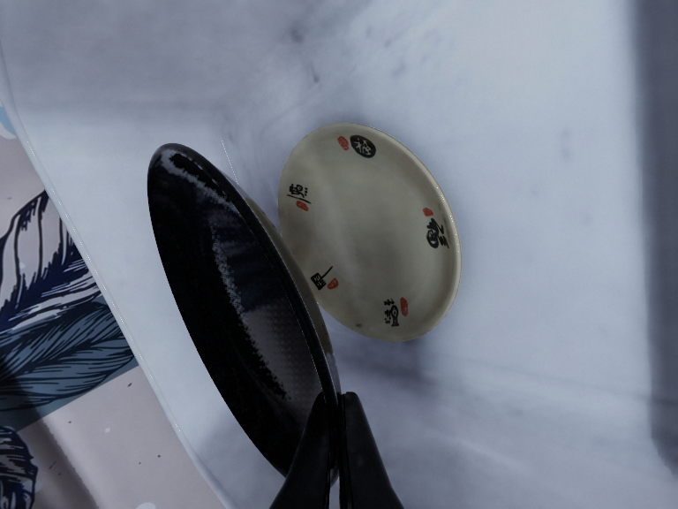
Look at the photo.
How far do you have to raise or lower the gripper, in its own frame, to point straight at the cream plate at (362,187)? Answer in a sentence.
Go 1.4 inches up.
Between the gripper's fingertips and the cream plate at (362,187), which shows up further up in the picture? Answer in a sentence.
The cream plate at (362,187) is further up in the picture.
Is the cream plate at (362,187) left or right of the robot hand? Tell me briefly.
My answer: right.
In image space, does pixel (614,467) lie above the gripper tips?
No.
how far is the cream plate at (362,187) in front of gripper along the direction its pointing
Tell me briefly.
The cream plate at (362,187): 5.3 inches.
